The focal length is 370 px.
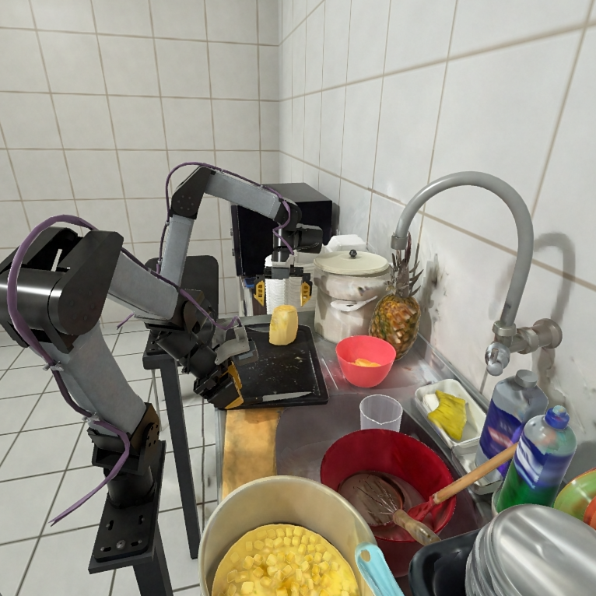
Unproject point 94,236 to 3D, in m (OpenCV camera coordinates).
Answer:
(-0.223, -0.068, 0.410)

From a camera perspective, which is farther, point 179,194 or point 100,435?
point 179,194

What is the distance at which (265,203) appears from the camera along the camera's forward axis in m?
0.915

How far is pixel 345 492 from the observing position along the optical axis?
70.0 centimetres

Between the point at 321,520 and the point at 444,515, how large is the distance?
0.211 metres

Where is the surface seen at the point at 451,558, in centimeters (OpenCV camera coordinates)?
(18.0, 30.4, 43.8)

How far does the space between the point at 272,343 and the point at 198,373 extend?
325 mm

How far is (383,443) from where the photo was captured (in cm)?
72.5

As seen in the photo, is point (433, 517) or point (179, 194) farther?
point (179, 194)

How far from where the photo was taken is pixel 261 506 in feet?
1.769

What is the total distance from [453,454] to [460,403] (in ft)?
0.407

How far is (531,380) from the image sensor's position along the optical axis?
1.763ft

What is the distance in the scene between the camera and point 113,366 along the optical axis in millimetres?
480

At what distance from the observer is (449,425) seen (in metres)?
0.710

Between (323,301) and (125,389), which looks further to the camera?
(323,301)

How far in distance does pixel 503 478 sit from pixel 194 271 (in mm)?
1806

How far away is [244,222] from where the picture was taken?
4.754ft

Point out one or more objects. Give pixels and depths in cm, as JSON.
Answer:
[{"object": "green dish soap bottle", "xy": [553, 452], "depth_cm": 46.3}, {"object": "clear measuring cup", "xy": [387, 408], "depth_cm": 79.5}, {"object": "whole unpeeled pineapple", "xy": [399, 331], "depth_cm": 89.1}]
